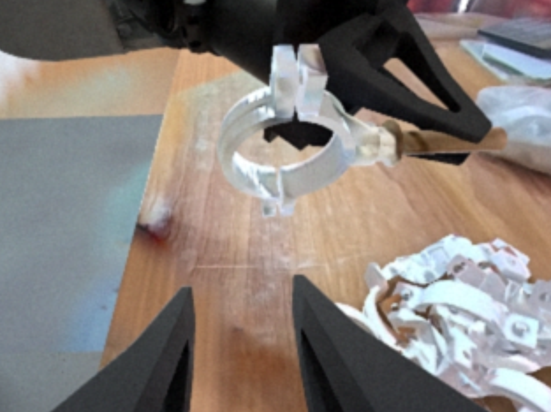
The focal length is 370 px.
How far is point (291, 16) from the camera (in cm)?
17.4
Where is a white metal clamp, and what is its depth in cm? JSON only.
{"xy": [354, 141], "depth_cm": 16.5}
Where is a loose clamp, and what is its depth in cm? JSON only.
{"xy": [462, 354], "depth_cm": 21.6}
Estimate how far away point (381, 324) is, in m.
0.25
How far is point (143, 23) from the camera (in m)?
0.28
